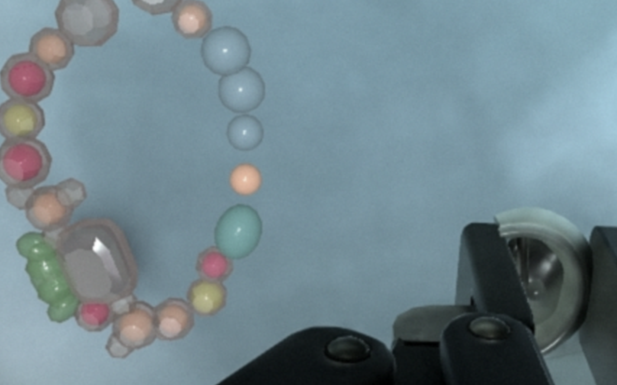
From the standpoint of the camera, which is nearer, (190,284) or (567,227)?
(567,227)

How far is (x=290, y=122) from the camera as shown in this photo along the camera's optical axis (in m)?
0.232

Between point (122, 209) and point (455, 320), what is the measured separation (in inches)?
5.25

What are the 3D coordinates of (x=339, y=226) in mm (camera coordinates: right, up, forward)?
(8, -8, 241)

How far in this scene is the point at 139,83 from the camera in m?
0.230

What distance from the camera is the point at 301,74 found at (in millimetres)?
227

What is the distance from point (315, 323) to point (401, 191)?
41 mm

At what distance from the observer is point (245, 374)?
113mm

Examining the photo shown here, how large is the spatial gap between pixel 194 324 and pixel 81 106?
0.199 feet

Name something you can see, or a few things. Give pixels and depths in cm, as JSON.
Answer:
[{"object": "colourful charm bracelet", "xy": [84, 262], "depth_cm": 23.4}]

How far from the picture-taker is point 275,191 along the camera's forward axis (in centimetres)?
23.8

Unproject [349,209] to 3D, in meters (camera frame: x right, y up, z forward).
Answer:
(0.010, -0.004, 0.239)

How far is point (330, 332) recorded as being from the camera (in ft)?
0.401

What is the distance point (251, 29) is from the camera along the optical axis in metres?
0.224

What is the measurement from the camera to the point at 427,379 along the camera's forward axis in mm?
122

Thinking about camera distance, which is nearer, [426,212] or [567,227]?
[567,227]
